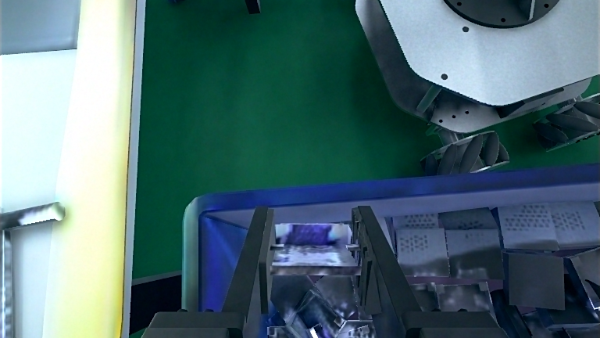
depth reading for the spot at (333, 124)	37.8 in
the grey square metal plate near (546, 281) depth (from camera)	11.1 in
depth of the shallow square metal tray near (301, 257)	6.8 in
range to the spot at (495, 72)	25.0 in
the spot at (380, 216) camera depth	12.6 in
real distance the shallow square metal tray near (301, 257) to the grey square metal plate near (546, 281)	9.4 in
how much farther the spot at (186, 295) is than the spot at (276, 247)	2.9 in
